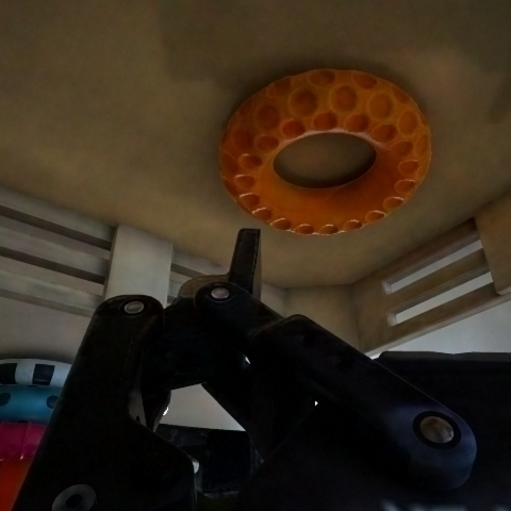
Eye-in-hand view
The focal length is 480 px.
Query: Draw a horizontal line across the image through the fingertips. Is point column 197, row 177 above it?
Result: Yep.
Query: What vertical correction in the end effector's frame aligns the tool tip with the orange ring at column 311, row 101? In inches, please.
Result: Up: 1.7 inches.
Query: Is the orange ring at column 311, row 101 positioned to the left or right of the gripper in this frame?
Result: Left.
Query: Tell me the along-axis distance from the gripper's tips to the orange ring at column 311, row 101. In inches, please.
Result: 0.8 inches.
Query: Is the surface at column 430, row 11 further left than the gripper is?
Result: Nope.
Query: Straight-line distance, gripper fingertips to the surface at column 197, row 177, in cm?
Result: 10.0 centimetres.
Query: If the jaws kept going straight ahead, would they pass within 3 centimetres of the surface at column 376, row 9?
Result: Nope.
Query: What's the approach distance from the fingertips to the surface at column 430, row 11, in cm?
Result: 2.8 centimetres.
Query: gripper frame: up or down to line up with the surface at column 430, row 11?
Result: Up.
